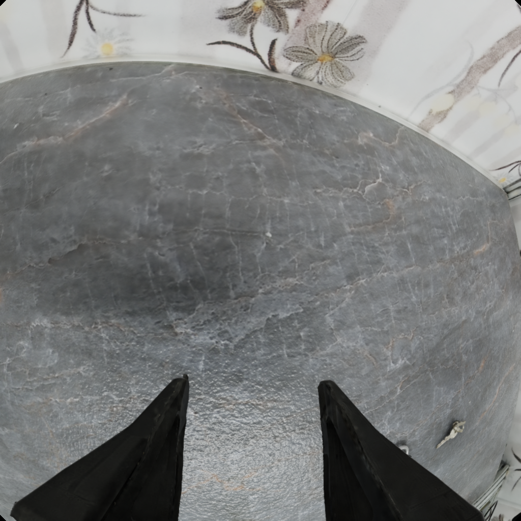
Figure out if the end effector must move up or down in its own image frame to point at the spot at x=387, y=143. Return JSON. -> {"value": "up"}
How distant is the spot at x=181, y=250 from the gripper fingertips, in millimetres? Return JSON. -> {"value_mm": 116}
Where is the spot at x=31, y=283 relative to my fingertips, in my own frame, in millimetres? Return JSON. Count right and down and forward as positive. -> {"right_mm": -178, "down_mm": -13, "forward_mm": 56}
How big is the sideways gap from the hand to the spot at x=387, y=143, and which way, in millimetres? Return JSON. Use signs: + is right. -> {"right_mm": 163}
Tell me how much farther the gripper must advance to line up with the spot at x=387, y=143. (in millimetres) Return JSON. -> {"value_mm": 232}
